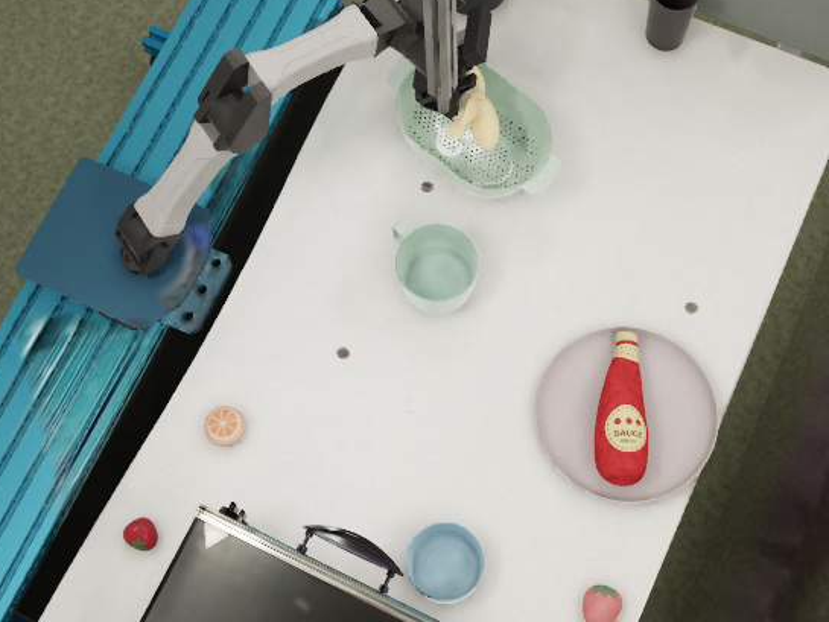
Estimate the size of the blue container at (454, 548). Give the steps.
Physical size ≈ 11.3 cm
Opposite edges: (445, 521), (445, 603)
Size in pixels = 603 - 521 = 82 px
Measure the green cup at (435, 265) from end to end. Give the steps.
Physical size ≈ 13.6 cm
Opposite edges: (435, 222), (435, 313)
Size in pixels = 313 - 222 = 91 px
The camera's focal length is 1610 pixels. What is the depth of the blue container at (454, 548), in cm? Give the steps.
Distance = focal length · physical size / size in pixels = 1610 · 11.3 / 82 = 221.9 cm
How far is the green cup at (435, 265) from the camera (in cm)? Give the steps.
Distance = focal length · physical size / size in pixels = 1610 · 13.6 / 91 = 240.6 cm
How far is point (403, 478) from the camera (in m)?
2.34
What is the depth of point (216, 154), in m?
2.23
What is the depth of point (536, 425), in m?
2.34
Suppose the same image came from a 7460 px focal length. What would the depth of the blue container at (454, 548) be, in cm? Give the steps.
Distance = focal length · physical size / size in pixels = 7460 · 11.3 / 82 = 1028.0 cm
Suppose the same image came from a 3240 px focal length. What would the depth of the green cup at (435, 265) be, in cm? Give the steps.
Distance = focal length · physical size / size in pixels = 3240 · 13.6 / 91 = 484.2 cm
